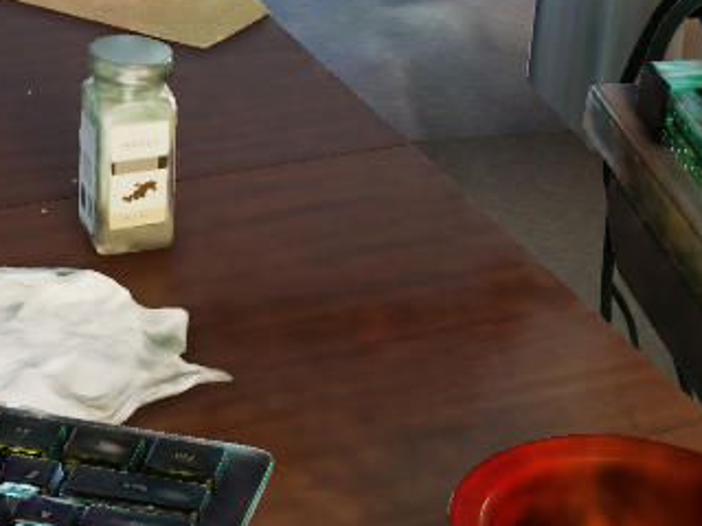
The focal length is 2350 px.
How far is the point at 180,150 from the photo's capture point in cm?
134.8

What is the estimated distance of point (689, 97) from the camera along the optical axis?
1.39 metres

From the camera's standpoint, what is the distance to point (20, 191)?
128.9 cm

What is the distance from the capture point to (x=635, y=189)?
141.1 cm

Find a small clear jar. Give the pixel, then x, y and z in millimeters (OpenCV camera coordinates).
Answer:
[132, 158], at (-112, -53, 1205)

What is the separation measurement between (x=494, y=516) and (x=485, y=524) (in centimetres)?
1.2

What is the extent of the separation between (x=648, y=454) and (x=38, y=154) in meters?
0.47

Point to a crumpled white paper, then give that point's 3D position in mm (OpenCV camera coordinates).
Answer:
(27,360), at (-154, 46, 1114)

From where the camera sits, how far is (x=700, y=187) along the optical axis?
136.0 centimetres

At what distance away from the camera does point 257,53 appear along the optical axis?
1476 mm

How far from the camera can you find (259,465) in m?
0.68

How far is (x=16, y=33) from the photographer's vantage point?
58.21 inches

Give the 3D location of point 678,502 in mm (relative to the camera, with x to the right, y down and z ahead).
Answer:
(140, 103, 1006)

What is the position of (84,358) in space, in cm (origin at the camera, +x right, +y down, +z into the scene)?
(-12.6, 4.5, 111.0)

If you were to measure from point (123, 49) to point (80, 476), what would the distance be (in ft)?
1.87
